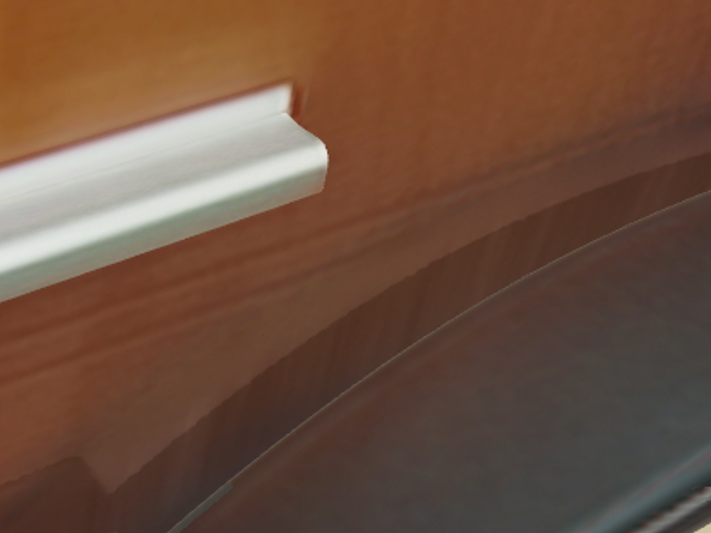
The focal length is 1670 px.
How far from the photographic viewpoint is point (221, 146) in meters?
0.276

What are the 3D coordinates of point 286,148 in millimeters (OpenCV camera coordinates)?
(-11, -19, 274)

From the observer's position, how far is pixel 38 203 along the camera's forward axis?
26.1cm

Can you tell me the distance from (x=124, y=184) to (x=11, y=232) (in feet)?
0.069

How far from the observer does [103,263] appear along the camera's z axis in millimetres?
263

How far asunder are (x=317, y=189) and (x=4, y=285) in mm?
57

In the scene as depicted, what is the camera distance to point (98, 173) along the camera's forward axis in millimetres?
268

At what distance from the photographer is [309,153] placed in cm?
27.5

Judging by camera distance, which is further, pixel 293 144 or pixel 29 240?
pixel 293 144

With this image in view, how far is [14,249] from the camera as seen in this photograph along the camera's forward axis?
0.825 ft

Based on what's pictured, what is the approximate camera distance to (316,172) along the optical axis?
0.277m

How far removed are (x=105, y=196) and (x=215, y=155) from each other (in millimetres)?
21

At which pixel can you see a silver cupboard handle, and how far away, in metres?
(35, 235), 0.253 metres

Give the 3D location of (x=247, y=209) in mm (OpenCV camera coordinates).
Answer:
(-18, -9, 274)

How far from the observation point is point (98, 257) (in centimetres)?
26.1

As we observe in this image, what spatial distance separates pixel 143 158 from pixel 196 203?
0.044 ft
